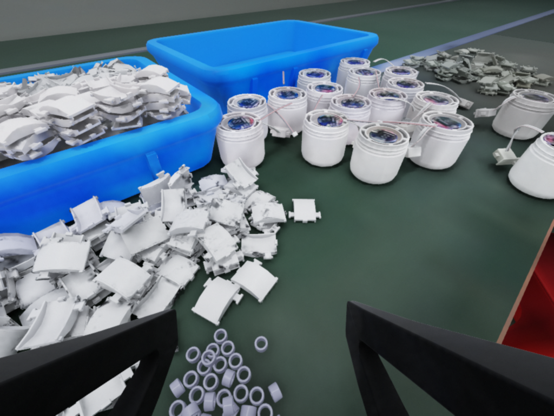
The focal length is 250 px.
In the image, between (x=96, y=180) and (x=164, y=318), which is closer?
(x=164, y=318)

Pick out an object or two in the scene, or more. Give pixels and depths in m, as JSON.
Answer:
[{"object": "white bracket cap", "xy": [300, 209], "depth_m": 0.243}, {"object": "white cylinder housing", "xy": [377, 149], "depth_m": 0.249}]

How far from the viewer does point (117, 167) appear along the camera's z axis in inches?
8.66

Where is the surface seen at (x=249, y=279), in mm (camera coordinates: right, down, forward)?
(-21, 54, 189)

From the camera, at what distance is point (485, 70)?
0.506 m

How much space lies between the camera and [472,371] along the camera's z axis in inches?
1.41

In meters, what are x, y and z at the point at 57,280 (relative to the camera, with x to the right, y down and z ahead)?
(-0.162, 0.053, 0.184)

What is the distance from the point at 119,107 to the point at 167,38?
1.275ft

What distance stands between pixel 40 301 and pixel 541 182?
17.75 inches

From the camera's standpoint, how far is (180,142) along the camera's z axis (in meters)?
0.241

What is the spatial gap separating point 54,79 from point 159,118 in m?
0.205

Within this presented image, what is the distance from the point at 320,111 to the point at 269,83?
136mm

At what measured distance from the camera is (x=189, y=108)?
291 mm

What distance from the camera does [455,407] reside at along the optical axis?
39 millimetres

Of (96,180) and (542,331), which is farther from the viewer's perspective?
(542,331)

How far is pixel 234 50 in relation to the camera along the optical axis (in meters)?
0.578

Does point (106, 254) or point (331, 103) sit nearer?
point (106, 254)

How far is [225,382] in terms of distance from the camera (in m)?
0.144
